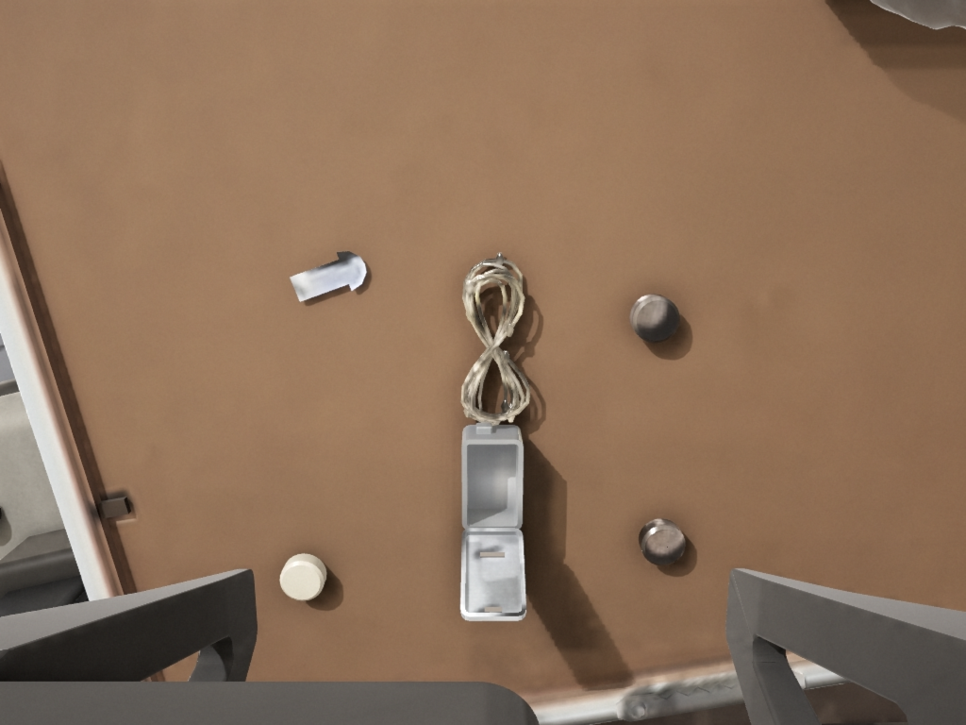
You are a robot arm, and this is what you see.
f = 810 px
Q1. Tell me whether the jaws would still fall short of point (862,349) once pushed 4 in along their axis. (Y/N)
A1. N

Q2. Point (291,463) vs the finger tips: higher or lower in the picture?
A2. higher

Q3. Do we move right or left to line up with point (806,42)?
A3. right

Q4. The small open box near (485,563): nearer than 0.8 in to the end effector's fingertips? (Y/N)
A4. N

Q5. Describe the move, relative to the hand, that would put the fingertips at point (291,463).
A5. left: 2.0 in, up: 0.2 in and forward: 2.4 in

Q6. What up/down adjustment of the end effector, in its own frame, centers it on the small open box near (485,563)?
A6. down: 0.5 in

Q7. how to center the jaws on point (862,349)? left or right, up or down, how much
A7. right: 3.7 in and up: 1.4 in

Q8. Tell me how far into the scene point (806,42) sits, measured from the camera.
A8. approx. 7.4 in

